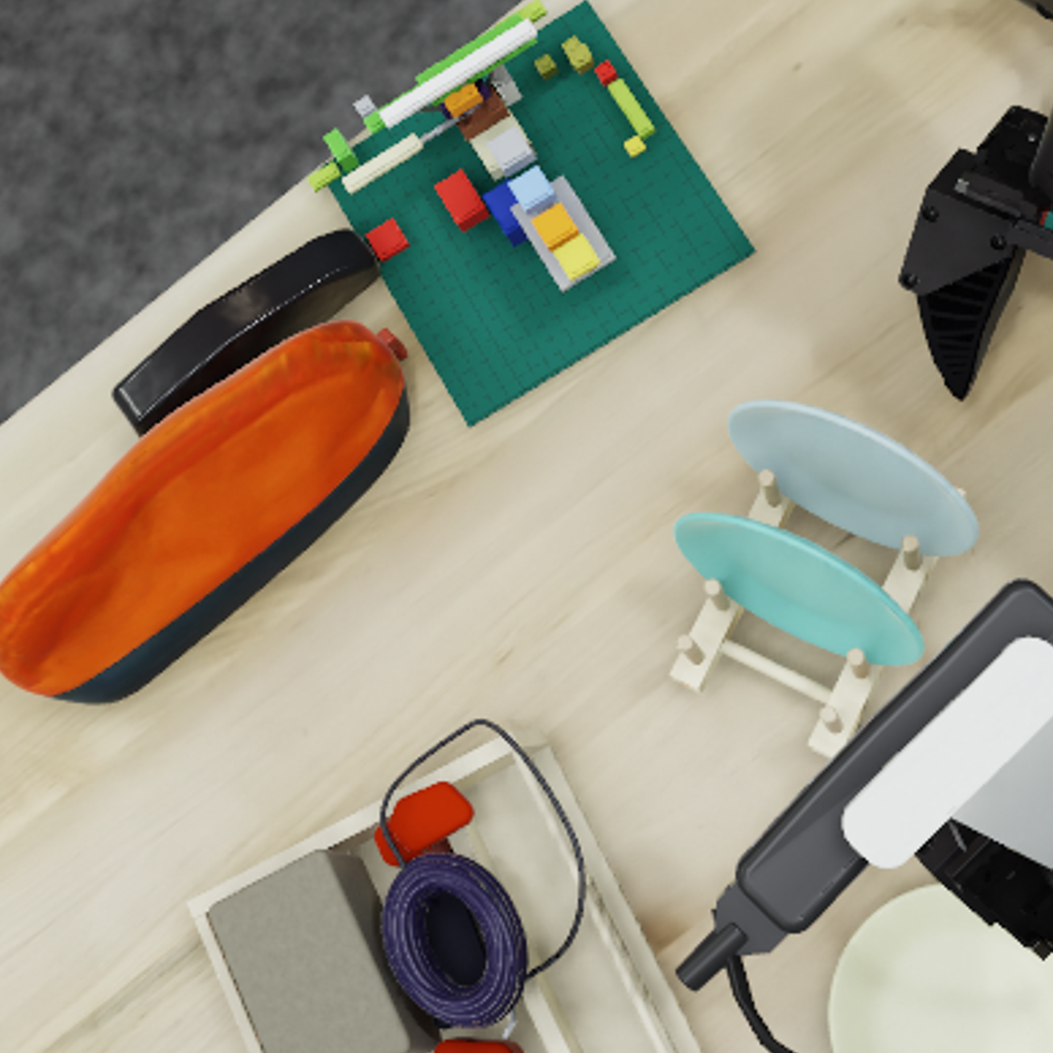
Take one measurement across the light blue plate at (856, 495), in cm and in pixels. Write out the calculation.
Real size ~ 11.3 cm
Opposite edges: (730, 415), (976, 538)
Size in the image = sqrt((976 - 730)**2 + (538 - 415)**2) = 275 px
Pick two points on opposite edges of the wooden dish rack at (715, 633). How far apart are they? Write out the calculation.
Real size ~ 8.2 cm
Opposite edges: (692, 627), (862, 712)
Size in the image = sqrt((862 - 692)**2 + (712 - 627)**2) = 190 px
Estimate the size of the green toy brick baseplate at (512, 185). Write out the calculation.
Real size ~ 15.8 cm
Opposite edges: (433, 65), (613, 339)
Size in the image = sqrt((613 - 433)**2 + (339 - 65)**2) = 328 px
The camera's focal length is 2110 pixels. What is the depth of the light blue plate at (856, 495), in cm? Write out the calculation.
Distance = focal length * real size / size in the image = 2110 * 11.3 / 275 = 86.7 cm
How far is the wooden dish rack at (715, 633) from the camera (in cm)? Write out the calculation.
Distance = focal length * real size / size in the image = 2110 * 8.2 / 190 = 91.1 cm
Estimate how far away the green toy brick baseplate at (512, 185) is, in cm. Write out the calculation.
Distance = focal length * real size / size in the image = 2110 * 15.8 / 328 = 101.6 cm
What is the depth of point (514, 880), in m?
0.94
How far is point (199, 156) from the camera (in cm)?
206.5
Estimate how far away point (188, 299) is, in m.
1.08
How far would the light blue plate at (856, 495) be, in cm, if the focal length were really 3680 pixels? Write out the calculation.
Distance = focal length * real size / size in the image = 3680 * 11.3 / 275 = 151.2 cm
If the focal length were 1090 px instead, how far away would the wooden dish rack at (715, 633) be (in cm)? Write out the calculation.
Distance = focal length * real size / size in the image = 1090 * 8.2 / 190 = 47.0 cm
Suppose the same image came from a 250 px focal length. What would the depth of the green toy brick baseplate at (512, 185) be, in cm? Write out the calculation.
Distance = focal length * real size / size in the image = 250 * 15.8 / 328 = 12.0 cm
